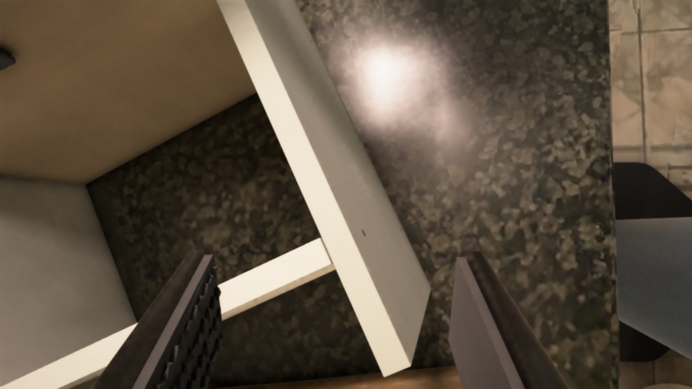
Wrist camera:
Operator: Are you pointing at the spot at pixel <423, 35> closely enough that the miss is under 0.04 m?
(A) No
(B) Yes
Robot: A
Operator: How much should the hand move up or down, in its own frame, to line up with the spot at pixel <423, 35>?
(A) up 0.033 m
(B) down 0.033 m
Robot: A
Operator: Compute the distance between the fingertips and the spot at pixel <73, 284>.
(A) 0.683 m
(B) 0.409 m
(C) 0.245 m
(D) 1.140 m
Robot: B
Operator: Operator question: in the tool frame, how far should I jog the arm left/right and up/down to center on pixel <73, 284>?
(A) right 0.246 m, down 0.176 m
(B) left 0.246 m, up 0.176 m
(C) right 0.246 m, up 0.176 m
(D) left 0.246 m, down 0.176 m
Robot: D
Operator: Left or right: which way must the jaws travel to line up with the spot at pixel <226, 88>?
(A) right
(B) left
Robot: B
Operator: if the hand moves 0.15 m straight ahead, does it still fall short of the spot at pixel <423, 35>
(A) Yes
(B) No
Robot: A
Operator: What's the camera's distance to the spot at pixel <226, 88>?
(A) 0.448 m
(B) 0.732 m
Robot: A
